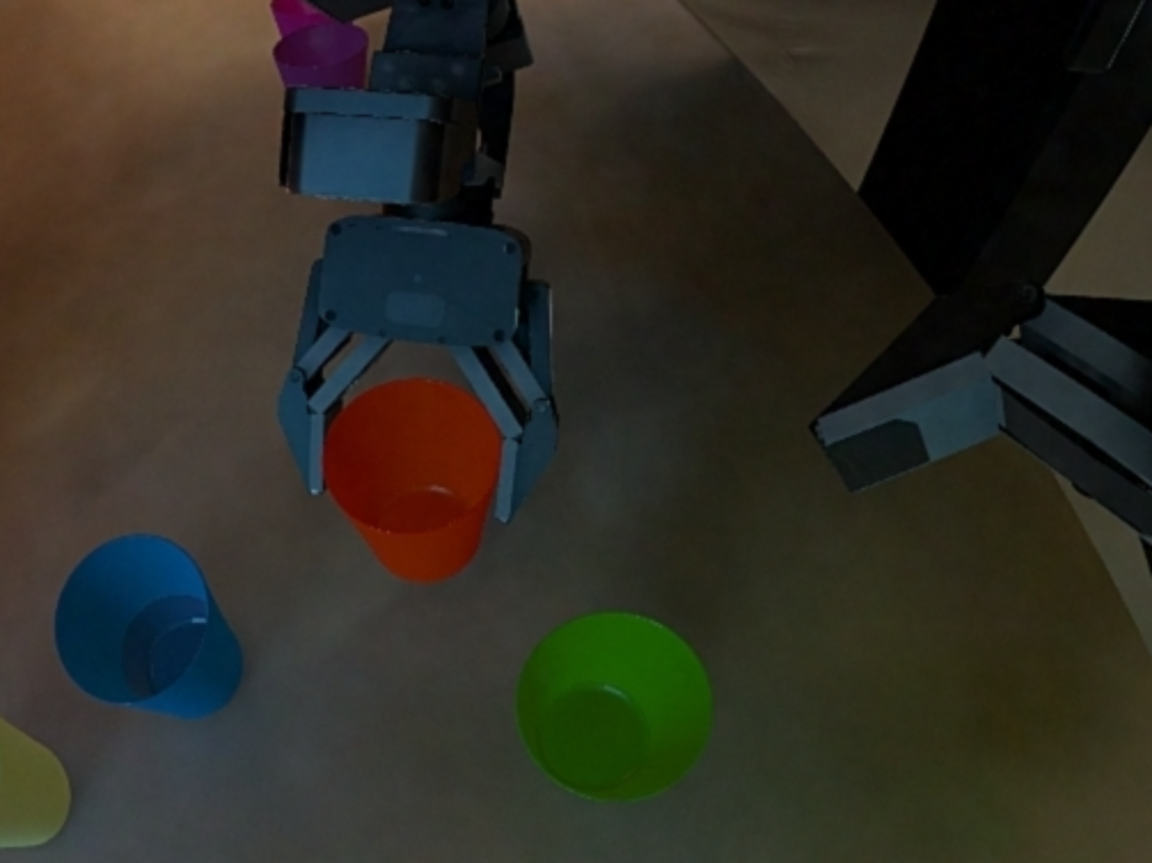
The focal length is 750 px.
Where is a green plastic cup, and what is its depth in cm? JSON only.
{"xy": [605, 742], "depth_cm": 34.9}
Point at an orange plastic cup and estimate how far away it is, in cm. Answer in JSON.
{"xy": [438, 502], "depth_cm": 39.8}
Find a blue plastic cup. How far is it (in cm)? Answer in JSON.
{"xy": [129, 600], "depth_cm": 32.3}
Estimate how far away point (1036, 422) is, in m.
0.127
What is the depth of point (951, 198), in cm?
54.6
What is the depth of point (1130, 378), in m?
0.116
